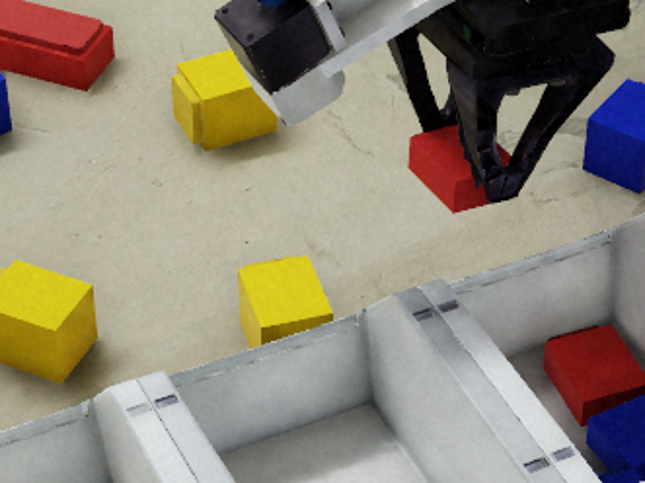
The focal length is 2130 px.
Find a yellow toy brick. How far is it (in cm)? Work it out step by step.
Location: (36, 304)
Endpoints: (18, 369), (51, 270)
Apparent size = √((51 − 18)² + (369 − 270)²) = 104 px
True size ≈ 4.5 cm
Depth = focal length × true size ÷ apparent size = 2130 × 4.5 ÷ 104 = 92.2 cm
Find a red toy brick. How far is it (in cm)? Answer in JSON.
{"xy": [443, 172], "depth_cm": 88.1}
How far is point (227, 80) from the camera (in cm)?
102.9
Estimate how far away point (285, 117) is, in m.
0.82
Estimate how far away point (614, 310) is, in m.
0.95
